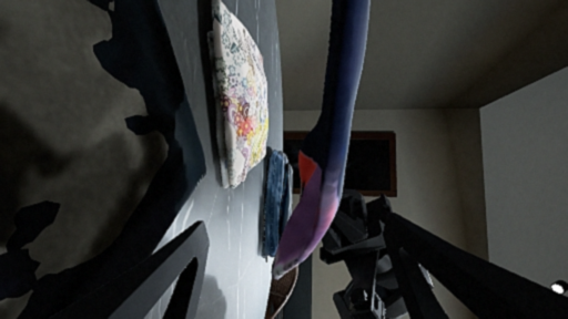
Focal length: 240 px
Input: Robot, how far are your fingertips from the point at [13, 12]? Use inches. Leave out the unit.
Output: 5.3
Input: How far is the point at [364, 316] beyond where the jaws currently end, along the gripper axis? Use inches. Leave out the unit.
Output: 2.0
Input: Quick one: in the hand's frame, is the point at [364, 316] up or down from the tool line, and how far? Use inches. Leave out the unit. Use signs: + is up.
Output: -6.6
